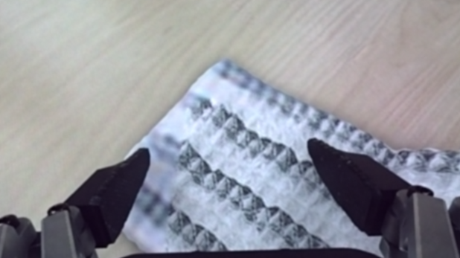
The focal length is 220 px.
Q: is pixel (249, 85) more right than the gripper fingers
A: Yes
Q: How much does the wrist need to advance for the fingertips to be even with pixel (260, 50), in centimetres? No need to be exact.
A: Approx. 6 centimetres
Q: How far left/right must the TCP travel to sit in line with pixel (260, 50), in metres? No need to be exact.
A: Right: 0.03 metres
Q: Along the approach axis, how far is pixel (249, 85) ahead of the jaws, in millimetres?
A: Approx. 33 millimetres
